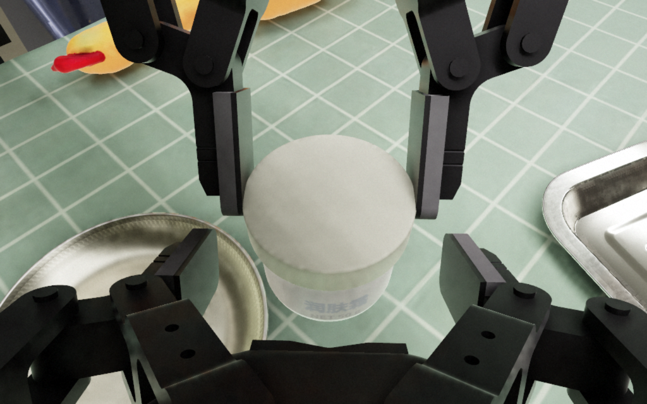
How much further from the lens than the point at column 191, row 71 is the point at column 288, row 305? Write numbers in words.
three centimetres

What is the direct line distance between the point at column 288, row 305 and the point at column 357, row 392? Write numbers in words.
eight centimetres

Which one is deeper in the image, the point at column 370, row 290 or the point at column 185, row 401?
the point at column 370, row 290

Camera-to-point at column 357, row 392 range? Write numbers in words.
seven centimetres

